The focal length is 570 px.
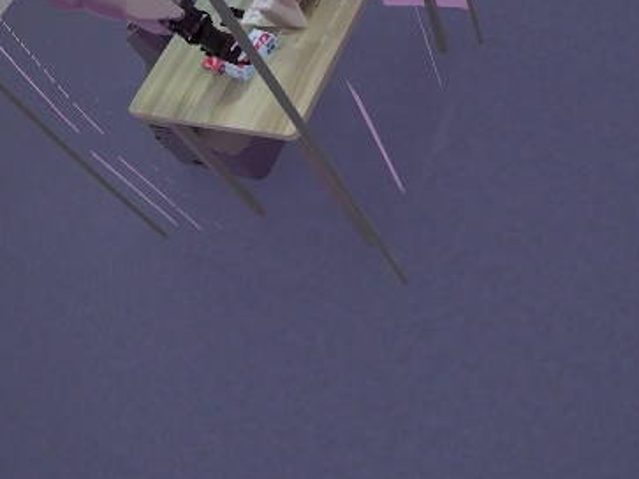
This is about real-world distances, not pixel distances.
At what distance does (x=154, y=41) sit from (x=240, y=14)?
783mm

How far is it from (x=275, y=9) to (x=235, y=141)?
0.704 m

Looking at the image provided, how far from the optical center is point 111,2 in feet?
4.106

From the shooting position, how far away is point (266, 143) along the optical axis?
83.15 inches

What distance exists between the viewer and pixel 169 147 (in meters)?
2.254

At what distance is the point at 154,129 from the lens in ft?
7.085

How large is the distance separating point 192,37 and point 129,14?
0.166 metres

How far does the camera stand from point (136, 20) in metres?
1.230

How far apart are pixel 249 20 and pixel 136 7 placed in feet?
1.168

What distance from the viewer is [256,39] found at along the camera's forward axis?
4.698 feet

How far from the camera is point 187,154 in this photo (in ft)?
7.356

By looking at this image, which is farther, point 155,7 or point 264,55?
point 264,55

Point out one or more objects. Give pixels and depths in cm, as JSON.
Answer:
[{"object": "wooden tiered shelf", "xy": [277, 6], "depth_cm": 140.8}]

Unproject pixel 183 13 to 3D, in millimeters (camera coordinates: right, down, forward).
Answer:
(-313, -510, 1202)

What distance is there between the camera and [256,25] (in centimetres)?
152.4

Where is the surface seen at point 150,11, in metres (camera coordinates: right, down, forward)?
(-0.399, -0.526, 1.217)

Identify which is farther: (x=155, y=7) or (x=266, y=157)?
(x=266, y=157)
